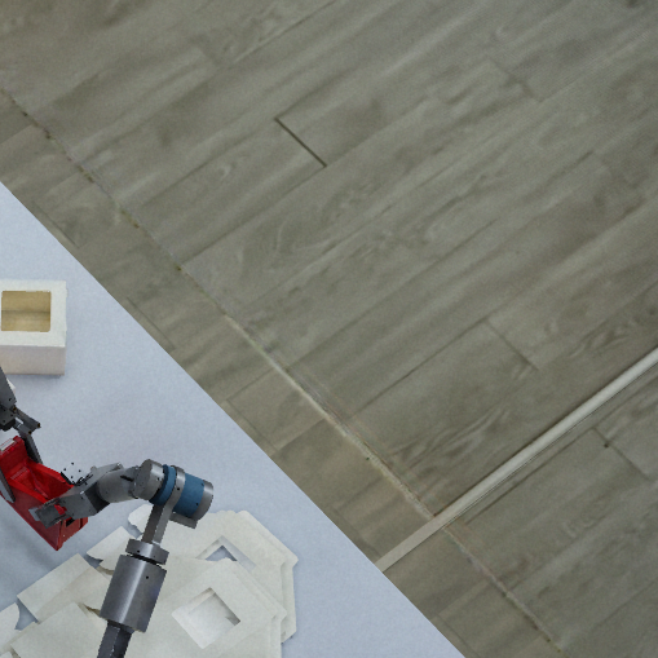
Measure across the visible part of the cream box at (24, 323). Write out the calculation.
Actual size ≈ 15.7 cm
Endpoints: (23, 374), (25, 279)
Size in the image = sqrt((25 - 23)^2 + (374 - 279)^2) = 95 px
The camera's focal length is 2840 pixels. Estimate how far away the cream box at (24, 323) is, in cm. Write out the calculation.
Depth = focal length * actual size / size in the image = 2840 * 15.7 / 95 = 469.3 cm
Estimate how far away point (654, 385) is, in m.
5.758
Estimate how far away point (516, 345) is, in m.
5.791
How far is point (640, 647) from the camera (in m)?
5.435
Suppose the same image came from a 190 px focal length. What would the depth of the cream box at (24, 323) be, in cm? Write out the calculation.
Depth = focal length * actual size / size in the image = 190 * 15.7 / 95 = 31.4 cm
